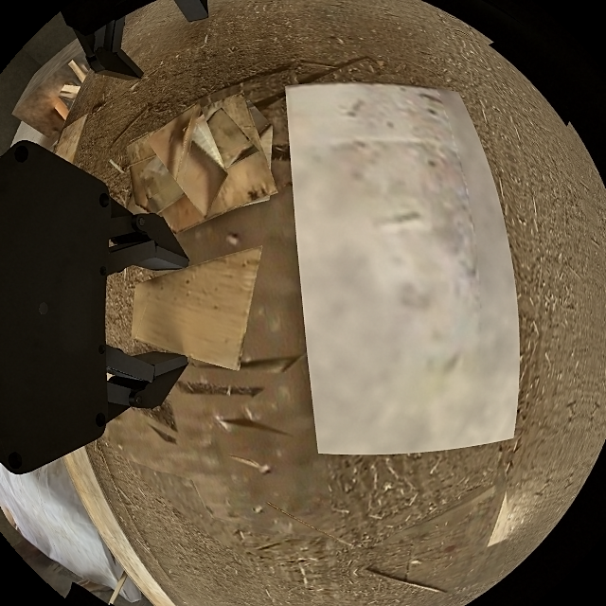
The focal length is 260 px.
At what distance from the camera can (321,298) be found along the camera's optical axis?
0.556ft

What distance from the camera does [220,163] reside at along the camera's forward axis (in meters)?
0.195

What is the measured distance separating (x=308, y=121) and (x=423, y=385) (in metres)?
0.219

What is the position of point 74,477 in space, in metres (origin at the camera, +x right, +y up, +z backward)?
(-0.317, -0.242, -0.203)

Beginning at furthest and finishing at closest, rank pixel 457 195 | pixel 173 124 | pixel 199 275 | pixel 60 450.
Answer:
pixel 173 124 → pixel 457 195 → pixel 199 275 → pixel 60 450

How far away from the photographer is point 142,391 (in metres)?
0.100

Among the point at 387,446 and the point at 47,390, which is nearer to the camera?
the point at 47,390

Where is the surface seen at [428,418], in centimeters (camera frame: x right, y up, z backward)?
(9.1, -8.3, -16.2)

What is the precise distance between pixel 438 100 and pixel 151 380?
1.012 ft

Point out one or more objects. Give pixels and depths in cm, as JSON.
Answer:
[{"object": "pale wood strip", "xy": [89, 484], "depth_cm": 20.1}, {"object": "whitish-grey slab", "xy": [437, 276], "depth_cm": 16.6}, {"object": "wood scrap", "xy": [204, 320], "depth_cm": 14.5}]

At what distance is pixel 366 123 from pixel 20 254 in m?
0.225

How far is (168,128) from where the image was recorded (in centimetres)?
20.1

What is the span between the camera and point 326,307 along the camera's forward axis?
169 mm

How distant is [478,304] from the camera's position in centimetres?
16.3

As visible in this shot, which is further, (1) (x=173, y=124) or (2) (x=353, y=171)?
(1) (x=173, y=124)

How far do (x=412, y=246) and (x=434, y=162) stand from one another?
3.06 inches

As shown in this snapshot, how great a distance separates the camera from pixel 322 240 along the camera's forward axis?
6.74 inches

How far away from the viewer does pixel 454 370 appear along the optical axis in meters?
0.162
